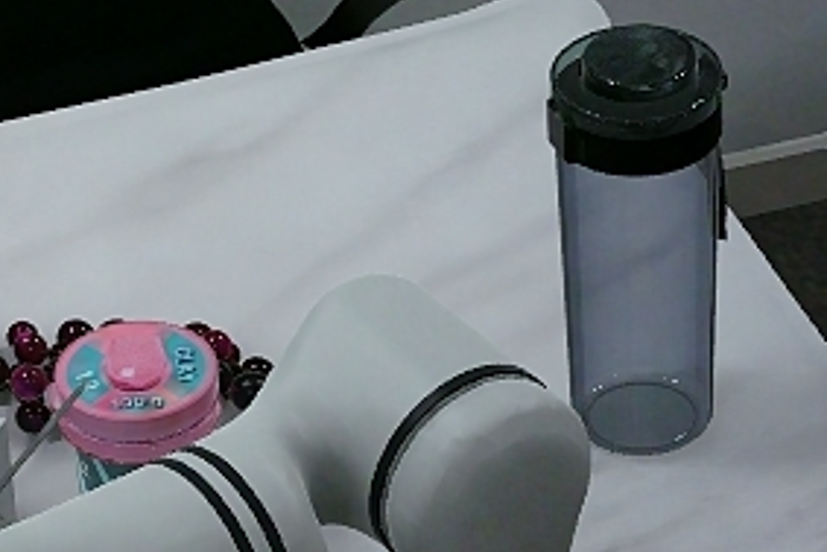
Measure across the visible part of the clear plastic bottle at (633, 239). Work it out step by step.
Physical size ≈ 7.3 cm
Edges: (561, 239), (718, 239)
Apparent size = 718 - 561 = 157 px
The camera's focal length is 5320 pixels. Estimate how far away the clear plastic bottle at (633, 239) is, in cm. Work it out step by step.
Depth = focal length × physical size / apparent size = 5320 × 7.3 / 157 = 247.4 cm
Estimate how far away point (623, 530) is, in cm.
251.6
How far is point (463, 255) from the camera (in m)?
2.70
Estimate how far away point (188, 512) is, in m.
1.84
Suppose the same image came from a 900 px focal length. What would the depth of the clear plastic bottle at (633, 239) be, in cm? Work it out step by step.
Depth = focal length × physical size / apparent size = 900 × 7.3 / 157 = 41.8 cm
